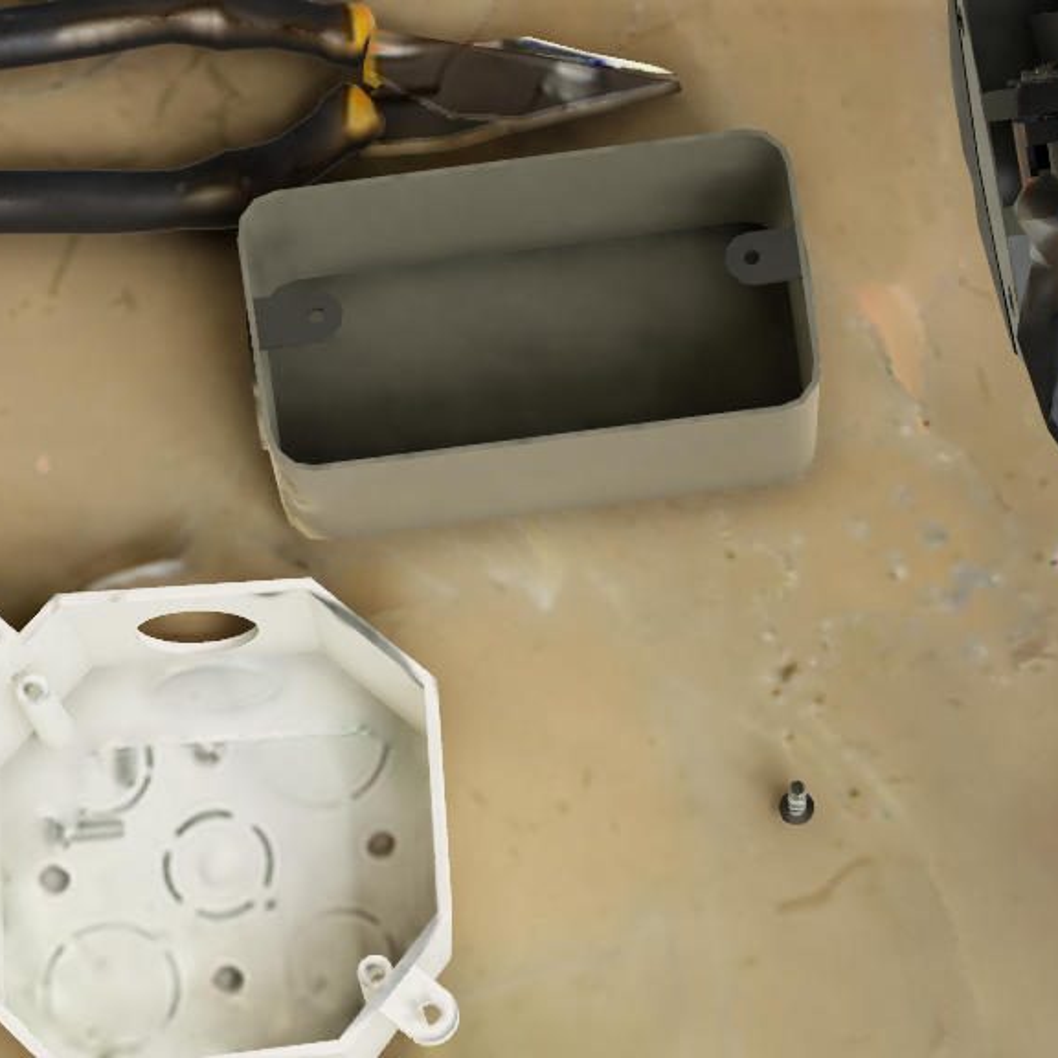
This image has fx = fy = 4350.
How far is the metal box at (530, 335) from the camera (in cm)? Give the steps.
Real size ~ 11.0 cm
Opposite edges: (251, 371), (815, 299)
Apparent size = sqrt((815 - 251)**2 + (371 - 299)**2) = 569 px
Distance = focal length * real size / apparent size = 4350 * 11.0 / 569 = 84.1 cm
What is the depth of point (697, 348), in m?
0.84
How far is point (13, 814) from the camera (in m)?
0.82
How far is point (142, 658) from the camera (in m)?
0.83
